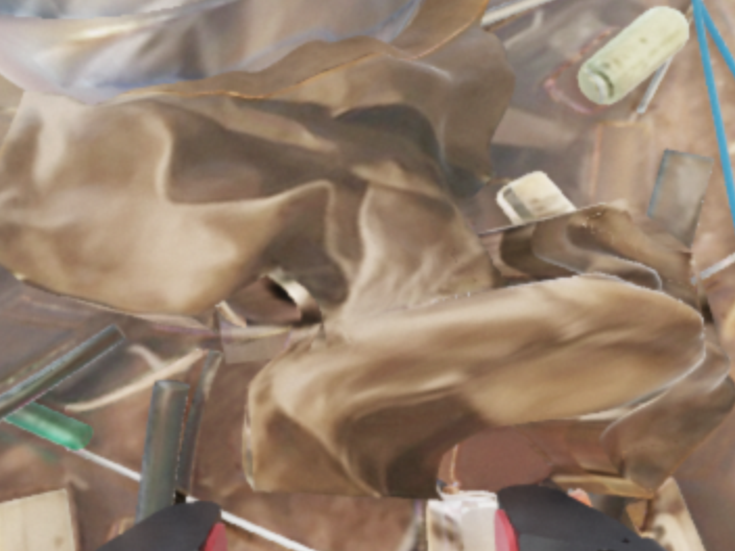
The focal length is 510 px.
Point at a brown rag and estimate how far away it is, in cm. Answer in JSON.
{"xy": [452, 339], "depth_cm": 17.1}
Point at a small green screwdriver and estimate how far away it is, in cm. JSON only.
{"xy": [67, 430], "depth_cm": 24.1}
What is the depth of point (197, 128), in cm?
21.9
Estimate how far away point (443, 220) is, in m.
0.211
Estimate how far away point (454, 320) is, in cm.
16.8
